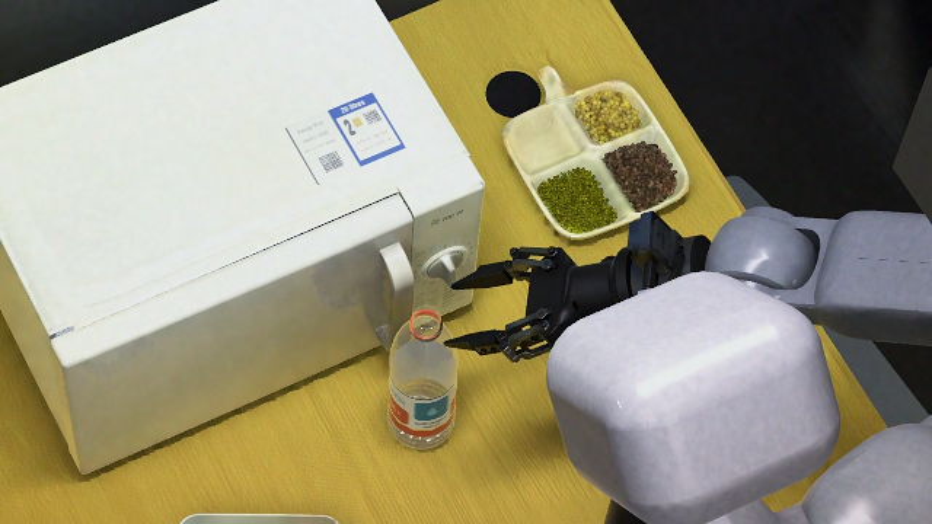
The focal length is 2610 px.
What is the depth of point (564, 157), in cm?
276.6
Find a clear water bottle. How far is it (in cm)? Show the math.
Pixel: (414, 350)
Edge pixels: (388, 375), (457, 378)
Span in the image = sqrt((457 - 388)^2 + (378 - 375)^2) = 69 px
Physical span ≈ 6.5 cm
Depth = focal length * physical span / span in the image = 2610 * 6.5 / 69 = 245.9 cm
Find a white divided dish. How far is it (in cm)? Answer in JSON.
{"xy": [548, 125], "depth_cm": 278.7}
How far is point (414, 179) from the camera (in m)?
2.452
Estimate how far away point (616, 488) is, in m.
1.589
